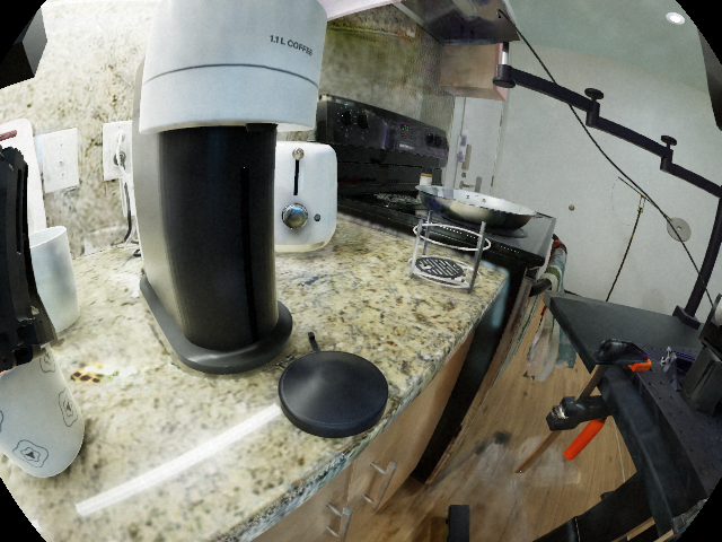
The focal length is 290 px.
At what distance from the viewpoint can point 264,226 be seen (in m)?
0.219

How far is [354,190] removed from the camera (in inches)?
34.12

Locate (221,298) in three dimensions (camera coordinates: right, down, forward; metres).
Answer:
(-0.111, 0.022, 0.208)

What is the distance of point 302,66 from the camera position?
14.6cm

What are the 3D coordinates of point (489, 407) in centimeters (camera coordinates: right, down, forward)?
(64.3, 68.3, 122.9)

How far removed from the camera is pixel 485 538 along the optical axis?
62.0cm

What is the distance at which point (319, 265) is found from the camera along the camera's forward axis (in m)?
0.460

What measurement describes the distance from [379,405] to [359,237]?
454mm

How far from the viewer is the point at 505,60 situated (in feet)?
1.131

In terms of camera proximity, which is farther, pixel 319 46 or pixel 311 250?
pixel 311 250

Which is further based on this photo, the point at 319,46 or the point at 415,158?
the point at 415,158

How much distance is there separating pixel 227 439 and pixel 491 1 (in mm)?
1301

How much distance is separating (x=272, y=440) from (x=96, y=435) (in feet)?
0.487

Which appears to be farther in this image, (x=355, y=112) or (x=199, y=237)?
(x=355, y=112)

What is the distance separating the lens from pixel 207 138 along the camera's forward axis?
0.157 meters

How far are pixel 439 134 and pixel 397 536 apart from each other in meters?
1.621

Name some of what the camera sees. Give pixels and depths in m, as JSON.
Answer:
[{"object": "pan", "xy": [442, 204], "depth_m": 0.582}, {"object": "black slotted disc", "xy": [459, 274], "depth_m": 0.446}]

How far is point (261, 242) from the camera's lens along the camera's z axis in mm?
220
